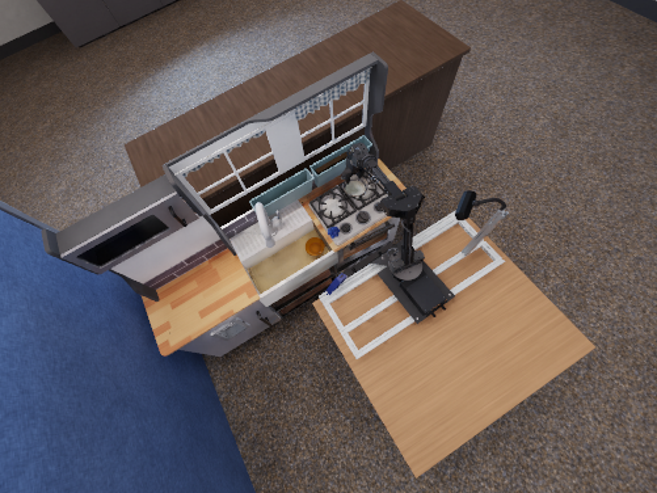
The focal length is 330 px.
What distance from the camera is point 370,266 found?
1.225 meters

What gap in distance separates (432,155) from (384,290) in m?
1.143

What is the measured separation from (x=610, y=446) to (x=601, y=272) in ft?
2.350

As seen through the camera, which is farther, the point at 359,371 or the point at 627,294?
the point at 627,294

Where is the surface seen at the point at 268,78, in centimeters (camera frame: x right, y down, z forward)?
(-28.6, -77.6, 139.9)

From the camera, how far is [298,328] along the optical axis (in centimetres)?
169.7

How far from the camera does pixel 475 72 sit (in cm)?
221.7

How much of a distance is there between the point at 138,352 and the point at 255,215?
2.002 ft

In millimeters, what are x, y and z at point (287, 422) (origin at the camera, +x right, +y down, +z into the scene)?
(-203, 761, 1564)

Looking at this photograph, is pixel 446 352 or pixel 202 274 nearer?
pixel 446 352

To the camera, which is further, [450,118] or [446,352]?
[450,118]

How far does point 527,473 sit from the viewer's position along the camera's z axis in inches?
58.80

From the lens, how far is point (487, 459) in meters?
1.510

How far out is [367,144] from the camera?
124.9 cm

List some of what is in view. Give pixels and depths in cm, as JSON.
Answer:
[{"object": "grey door", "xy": [235, 327], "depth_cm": 141.7}, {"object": "microwave door", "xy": [102, 253], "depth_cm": 84.0}]

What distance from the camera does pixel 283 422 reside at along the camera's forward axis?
1.564m

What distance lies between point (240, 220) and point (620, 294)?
1.743 m

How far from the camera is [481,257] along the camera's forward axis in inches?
48.73
